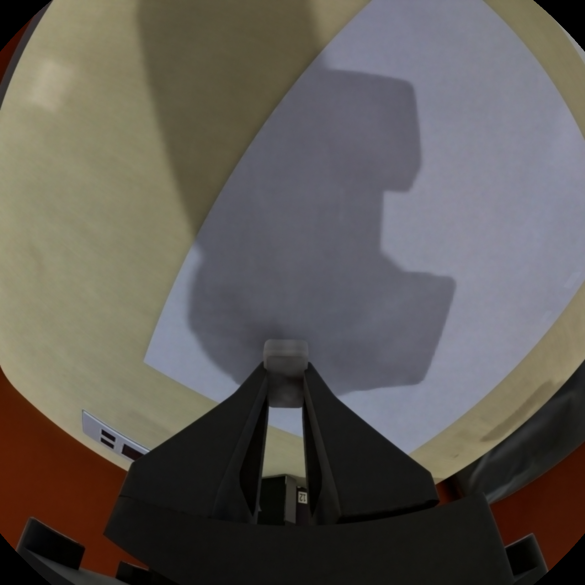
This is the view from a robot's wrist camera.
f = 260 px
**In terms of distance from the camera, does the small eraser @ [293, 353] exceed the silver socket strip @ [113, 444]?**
No.

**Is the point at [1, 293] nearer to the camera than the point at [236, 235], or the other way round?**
The point at [236, 235].

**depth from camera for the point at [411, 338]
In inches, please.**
Around 4.9 inches.

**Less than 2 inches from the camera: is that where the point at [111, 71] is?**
No.

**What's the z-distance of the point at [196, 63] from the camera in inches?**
Around 2.9 inches.

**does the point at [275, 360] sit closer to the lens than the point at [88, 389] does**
Yes.

